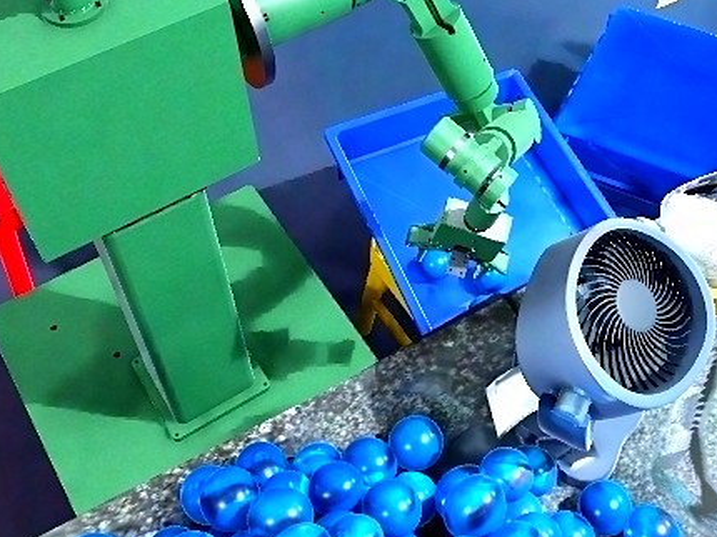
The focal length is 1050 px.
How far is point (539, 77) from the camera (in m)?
2.769
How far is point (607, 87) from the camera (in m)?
2.279
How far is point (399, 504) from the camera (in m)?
1.148
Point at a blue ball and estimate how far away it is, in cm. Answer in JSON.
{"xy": [419, 454], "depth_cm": 124.4}
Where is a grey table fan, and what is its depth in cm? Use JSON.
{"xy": [641, 291], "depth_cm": 117.8}
